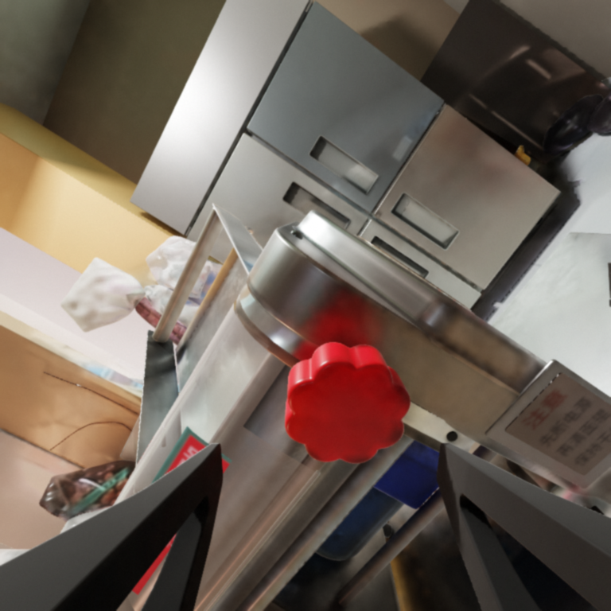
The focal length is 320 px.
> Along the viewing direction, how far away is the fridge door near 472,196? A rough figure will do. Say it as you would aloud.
one hundred fifty-seven centimetres
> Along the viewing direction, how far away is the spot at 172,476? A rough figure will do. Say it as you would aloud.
seven centimetres
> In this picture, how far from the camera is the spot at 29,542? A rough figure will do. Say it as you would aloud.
eighty-five centimetres
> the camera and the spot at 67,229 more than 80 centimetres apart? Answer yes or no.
yes
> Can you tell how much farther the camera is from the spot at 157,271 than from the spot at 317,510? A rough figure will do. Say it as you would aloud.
one hundred thirty-seven centimetres
